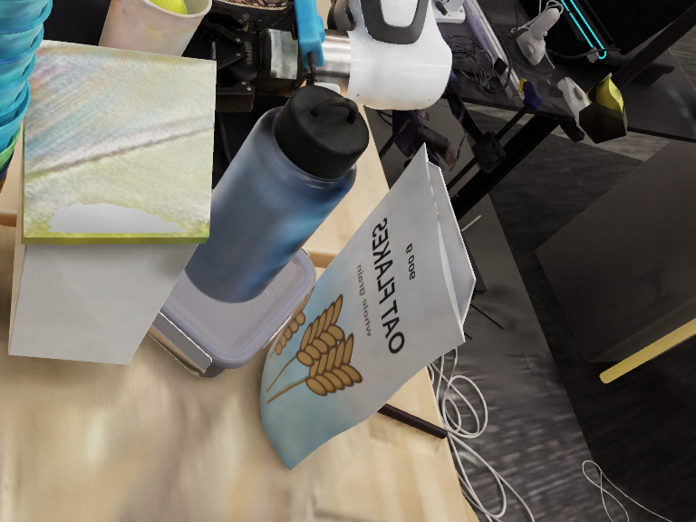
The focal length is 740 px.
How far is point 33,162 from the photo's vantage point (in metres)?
0.457

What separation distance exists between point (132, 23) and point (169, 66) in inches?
9.28

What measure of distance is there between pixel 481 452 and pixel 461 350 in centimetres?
33.8

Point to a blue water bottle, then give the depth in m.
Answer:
(271,200), 0.559 m

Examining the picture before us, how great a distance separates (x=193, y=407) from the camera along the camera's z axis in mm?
659

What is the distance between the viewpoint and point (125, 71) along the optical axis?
53.2 centimetres

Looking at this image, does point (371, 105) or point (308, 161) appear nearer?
point (308, 161)

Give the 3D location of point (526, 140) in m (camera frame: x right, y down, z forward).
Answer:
(0.535, -0.363, 2.211)

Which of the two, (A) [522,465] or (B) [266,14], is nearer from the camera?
(B) [266,14]

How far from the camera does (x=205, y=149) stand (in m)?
0.516

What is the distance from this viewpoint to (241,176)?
0.569 metres

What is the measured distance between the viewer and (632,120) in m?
1.788

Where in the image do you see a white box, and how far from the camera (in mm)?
(120,192), 469 mm

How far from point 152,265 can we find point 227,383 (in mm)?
232

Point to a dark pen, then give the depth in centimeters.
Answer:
[386, 410], 75.4 centimeters

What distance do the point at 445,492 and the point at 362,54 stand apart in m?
0.488

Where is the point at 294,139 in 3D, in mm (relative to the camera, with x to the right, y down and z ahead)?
(-38, -88, 532)

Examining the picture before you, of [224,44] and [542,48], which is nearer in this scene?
[224,44]

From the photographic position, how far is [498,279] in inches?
103.66

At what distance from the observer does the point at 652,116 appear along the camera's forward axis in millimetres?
1862
